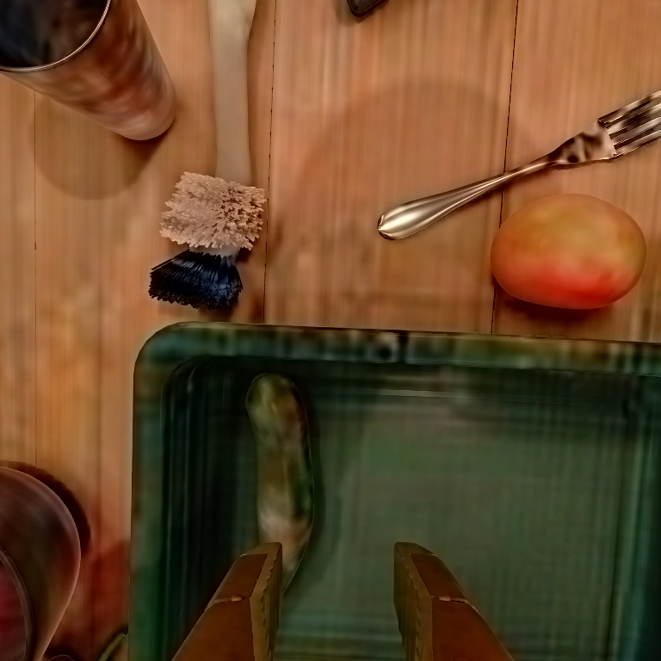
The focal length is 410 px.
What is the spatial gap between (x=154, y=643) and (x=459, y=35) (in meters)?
0.39

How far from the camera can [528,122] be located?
0.26 metres

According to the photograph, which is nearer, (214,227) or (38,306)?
(214,227)

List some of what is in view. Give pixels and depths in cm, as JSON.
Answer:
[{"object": "green vegetable", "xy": [277, 517], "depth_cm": 24.1}]

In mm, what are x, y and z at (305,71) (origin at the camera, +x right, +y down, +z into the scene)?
(-16, -163, 261)

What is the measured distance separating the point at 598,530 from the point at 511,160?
0.828 feet

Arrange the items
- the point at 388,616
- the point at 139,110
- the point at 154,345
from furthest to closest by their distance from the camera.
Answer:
the point at 388,616 → the point at 139,110 → the point at 154,345

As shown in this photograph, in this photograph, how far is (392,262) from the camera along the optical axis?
0.27 m

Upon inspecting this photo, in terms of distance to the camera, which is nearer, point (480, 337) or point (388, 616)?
point (480, 337)

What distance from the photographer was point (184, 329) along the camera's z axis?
200 millimetres

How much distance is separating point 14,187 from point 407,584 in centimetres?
31.6

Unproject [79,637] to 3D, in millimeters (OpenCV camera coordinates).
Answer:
(-175, 215, 290)

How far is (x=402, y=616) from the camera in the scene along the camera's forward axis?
0.15m

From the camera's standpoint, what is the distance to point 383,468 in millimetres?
275

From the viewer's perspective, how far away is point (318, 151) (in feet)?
0.87

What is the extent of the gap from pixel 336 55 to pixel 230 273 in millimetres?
153

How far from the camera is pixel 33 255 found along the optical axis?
26.9 centimetres

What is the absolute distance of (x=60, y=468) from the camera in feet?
0.92
